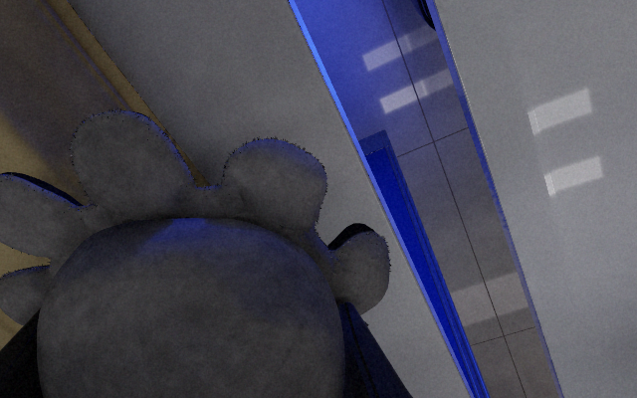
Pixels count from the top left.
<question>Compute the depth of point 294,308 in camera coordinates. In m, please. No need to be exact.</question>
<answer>about 0.08 m</answer>
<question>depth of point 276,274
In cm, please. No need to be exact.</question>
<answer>about 8 cm</answer>
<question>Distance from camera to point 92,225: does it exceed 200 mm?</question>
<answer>no</answer>
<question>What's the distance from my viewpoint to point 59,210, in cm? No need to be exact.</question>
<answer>about 10 cm</answer>
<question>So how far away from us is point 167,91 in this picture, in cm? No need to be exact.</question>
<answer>about 19 cm</answer>
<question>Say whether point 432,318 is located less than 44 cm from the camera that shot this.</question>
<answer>yes</answer>
